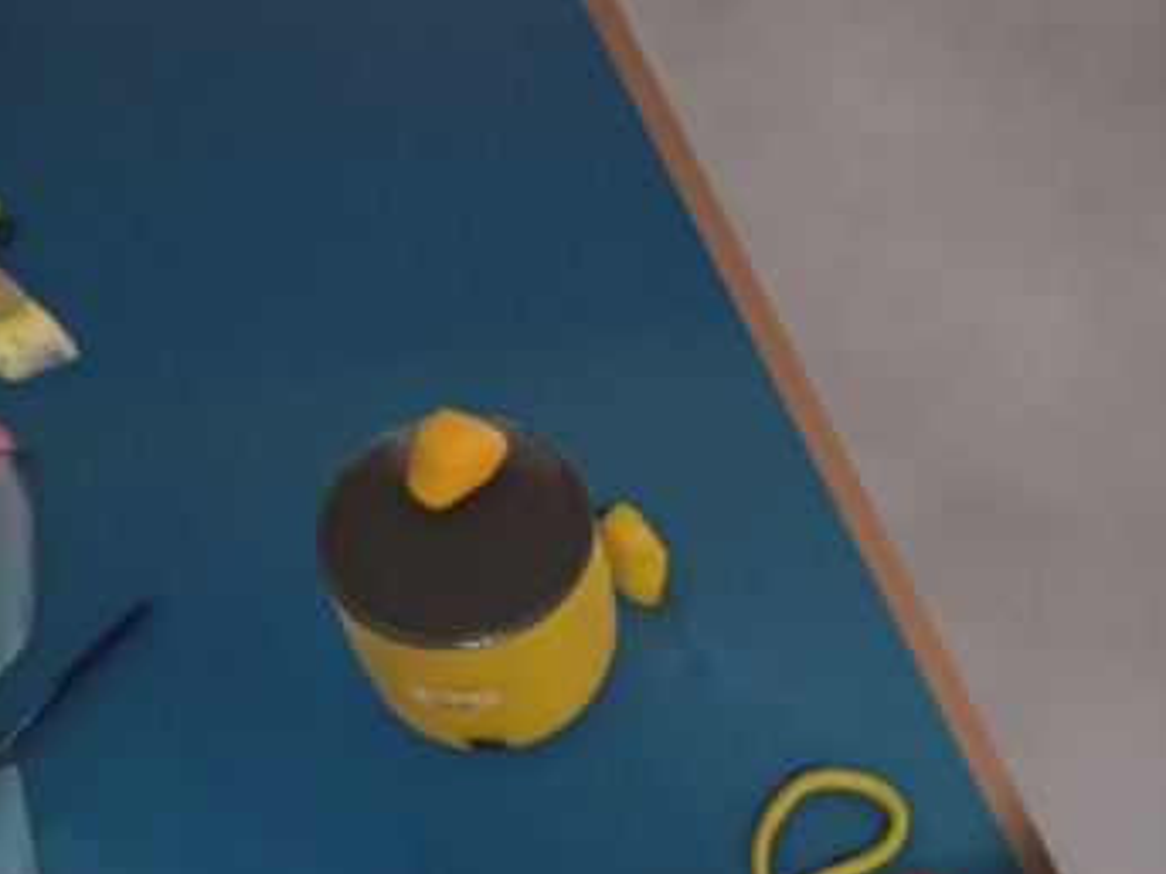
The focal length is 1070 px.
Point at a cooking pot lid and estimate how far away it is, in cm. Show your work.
Pixel: (399, 528)
Endpoints: (370, 615), (540, 445)
Apparent size = √((540 − 370)² + (615 − 445)²) = 240 px
Physical size ≈ 12.6 cm
Depth = focal length × physical size ÷ apparent size = 1070 × 12.6 ÷ 240 = 56.2 cm
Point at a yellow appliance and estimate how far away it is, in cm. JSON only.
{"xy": [552, 668], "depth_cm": 55.8}
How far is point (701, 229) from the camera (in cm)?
88.6
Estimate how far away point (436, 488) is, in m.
0.531
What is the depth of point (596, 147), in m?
0.933
